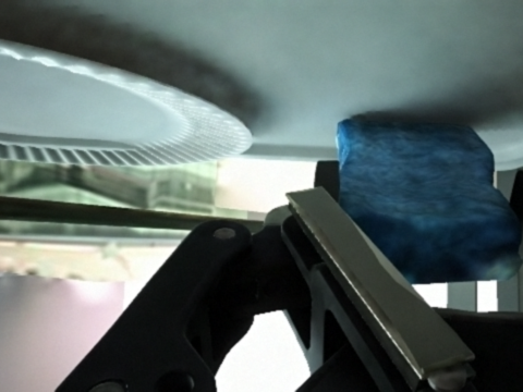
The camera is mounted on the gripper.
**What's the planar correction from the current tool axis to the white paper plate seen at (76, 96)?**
Left by 134 mm, up by 16 mm.

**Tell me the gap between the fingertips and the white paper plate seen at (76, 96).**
143 mm.

